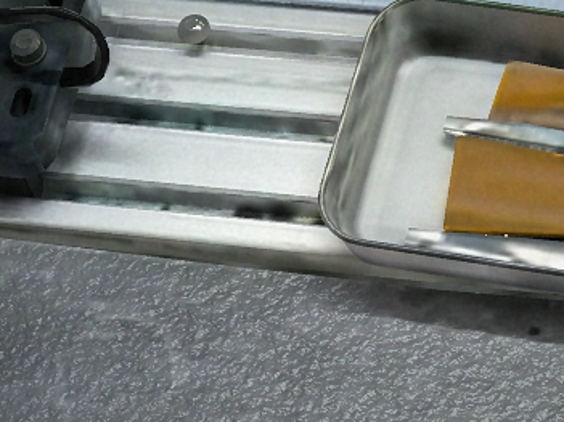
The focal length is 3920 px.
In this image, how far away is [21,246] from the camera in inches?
47.78

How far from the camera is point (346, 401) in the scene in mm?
1158

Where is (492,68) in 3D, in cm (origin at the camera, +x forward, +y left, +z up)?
(119.9, -6.4, 4.4)

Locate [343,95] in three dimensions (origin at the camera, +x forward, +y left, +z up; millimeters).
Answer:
(1215, -19, 36)

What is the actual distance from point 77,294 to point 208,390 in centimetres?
5.7

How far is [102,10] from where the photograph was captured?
125.3cm

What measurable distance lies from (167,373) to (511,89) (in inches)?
5.34

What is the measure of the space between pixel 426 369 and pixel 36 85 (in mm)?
154

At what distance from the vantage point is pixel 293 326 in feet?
3.860

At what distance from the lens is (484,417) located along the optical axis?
1145mm

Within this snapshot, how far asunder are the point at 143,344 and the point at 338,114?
0.096 meters

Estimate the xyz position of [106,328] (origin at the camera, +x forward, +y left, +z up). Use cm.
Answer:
(119.1, 5.3, -3.6)

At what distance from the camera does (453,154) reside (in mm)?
1183

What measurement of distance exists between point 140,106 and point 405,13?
0.317 ft

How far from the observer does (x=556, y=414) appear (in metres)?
1.141

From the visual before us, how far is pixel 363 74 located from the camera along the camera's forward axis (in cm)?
118.6

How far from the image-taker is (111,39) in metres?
1.258
